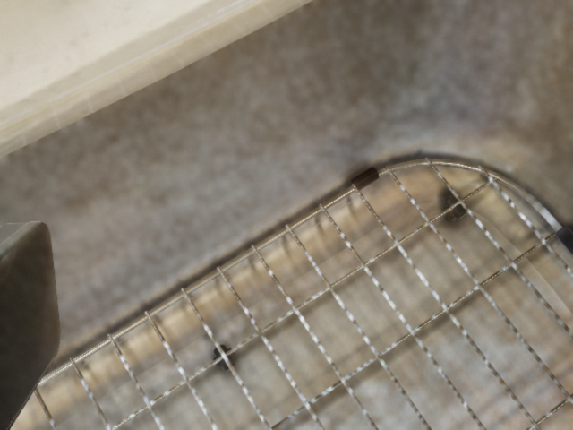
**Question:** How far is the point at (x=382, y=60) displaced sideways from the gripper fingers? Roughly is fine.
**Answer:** The left/right displacement of the point at (x=382, y=60) relative to the tool tip is 5 centimetres right.

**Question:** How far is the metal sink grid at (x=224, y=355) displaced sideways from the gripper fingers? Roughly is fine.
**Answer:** The left/right displacement of the metal sink grid at (x=224, y=355) relative to the tool tip is 5 centimetres left.

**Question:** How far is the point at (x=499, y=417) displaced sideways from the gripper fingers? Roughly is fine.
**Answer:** The left/right displacement of the point at (x=499, y=417) relative to the tool tip is 13 centimetres right.

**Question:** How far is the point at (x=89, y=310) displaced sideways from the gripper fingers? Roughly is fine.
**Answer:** The left/right displacement of the point at (x=89, y=310) relative to the tool tip is 13 centimetres left.

